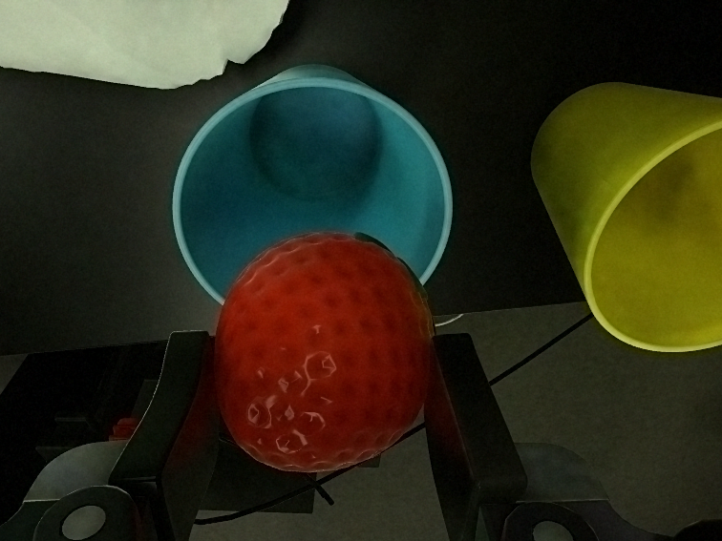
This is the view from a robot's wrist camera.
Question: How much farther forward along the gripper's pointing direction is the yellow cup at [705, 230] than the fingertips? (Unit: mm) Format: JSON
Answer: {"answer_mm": 104}

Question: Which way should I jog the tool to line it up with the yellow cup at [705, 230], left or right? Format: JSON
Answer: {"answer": "right"}

